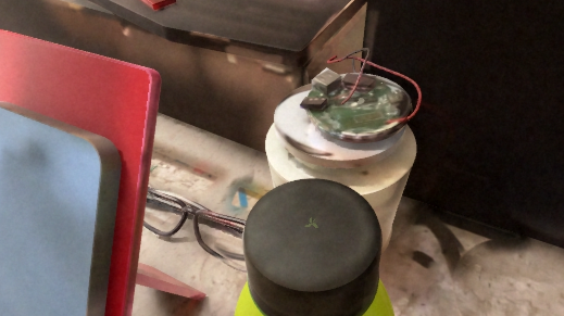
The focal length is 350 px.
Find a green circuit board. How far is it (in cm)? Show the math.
Pixel: (361, 119)
Opposite edges: (302, 99), (409, 115)
Size in the image = sqrt((409 - 302)**2 + (115 - 99)**2) = 108 px
True size ~ 6.1 cm
Depth = focal length * true size / size in the image = 350 * 6.1 / 108 = 19.8 cm
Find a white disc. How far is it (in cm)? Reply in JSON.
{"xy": [331, 156], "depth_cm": 18.7}
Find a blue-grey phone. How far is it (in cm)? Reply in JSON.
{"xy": [39, 261], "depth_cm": 14.3}
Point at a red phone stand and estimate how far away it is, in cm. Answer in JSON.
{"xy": [70, 93], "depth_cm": 13.7}
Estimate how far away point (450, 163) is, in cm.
25.6
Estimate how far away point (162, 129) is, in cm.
37.5
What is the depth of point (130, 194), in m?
0.13
